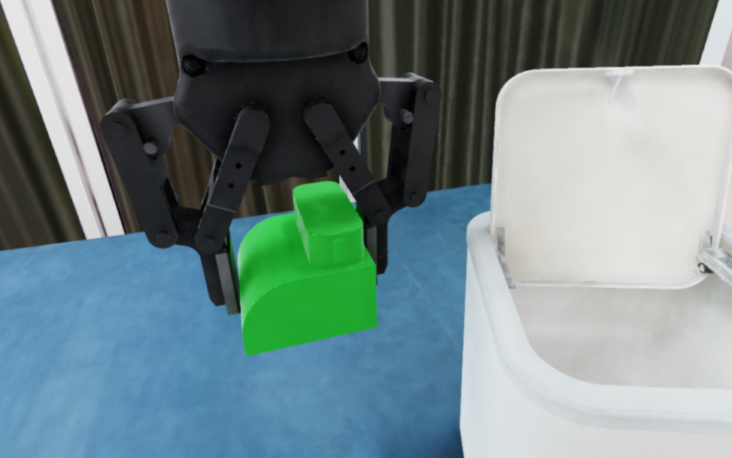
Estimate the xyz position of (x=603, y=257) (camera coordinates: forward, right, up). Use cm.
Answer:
(24.4, 12.9, -1.5)

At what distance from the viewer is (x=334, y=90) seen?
0.17m

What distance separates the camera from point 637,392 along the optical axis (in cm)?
14.7

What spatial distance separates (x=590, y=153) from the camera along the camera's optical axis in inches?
9.00

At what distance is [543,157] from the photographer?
0.23 meters

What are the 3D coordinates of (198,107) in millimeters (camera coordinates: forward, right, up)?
(161, -64, 47)

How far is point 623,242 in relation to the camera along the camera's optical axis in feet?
0.79

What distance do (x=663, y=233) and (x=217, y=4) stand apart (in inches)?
9.52

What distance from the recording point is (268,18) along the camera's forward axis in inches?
5.14

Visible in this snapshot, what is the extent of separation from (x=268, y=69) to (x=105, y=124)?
0.206ft

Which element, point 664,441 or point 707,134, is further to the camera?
point 707,134

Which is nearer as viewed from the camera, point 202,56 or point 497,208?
point 202,56

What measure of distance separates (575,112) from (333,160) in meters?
0.13

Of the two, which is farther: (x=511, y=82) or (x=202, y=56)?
(x=511, y=82)

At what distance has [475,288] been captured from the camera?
226 millimetres

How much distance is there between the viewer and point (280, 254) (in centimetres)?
20.7

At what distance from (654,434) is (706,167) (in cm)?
15.1
